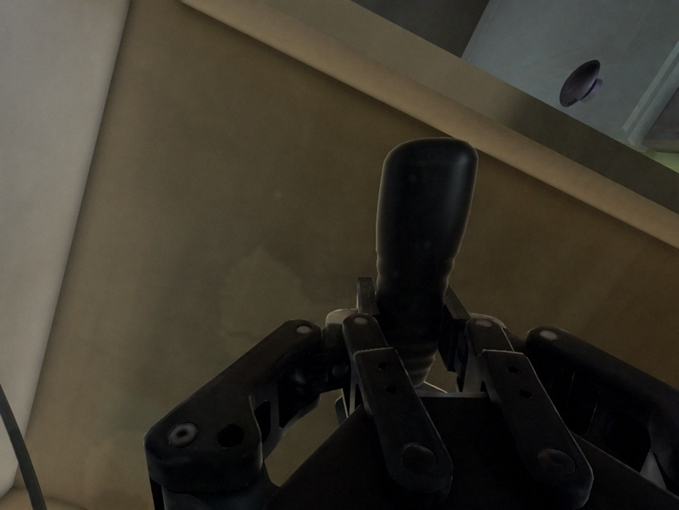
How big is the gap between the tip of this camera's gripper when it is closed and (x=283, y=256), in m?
0.078

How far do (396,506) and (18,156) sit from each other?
0.607 ft

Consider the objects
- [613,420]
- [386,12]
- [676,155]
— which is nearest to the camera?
[613,420]

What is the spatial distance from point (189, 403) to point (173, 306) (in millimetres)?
157

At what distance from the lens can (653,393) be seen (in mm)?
95

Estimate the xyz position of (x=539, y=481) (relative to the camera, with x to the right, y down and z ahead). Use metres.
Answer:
(0.035, 0.040, 0.067)

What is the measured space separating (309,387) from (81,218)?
175 mm

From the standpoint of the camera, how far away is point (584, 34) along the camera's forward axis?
323 millimetres

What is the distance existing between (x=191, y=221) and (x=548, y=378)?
18.4 cm

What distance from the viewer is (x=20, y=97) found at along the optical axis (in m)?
0.144

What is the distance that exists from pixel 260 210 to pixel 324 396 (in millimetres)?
126

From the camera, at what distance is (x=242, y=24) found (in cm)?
15.7

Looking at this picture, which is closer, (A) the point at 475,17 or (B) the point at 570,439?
(B) the point at 570,439

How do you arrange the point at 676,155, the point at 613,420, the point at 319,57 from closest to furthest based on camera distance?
1. the point at 613,420
2. the point at 319,57
3. the point at 676,155

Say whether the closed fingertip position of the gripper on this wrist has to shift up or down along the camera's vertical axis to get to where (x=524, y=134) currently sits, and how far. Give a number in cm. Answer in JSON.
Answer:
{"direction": "up", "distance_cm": 5.5}

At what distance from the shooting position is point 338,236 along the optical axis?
0.703ft

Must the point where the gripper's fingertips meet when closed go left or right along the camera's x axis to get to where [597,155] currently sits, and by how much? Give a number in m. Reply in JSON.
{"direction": "right", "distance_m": 0.049}

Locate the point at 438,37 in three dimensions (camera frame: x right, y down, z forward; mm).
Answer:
(221, -484, 851)

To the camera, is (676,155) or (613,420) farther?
(676,155)

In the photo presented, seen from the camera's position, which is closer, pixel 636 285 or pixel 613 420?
pixel 613 420

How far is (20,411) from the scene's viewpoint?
24.2 cm

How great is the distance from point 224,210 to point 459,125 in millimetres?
129

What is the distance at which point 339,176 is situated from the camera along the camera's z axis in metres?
0.204

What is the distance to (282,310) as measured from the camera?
0.751ft

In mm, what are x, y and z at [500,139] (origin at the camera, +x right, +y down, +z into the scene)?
(57, -41, 136)

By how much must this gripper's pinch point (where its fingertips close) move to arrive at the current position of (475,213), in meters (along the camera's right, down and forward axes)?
(0.048, -0.043, 0.038)

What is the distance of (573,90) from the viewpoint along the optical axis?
0.261 m
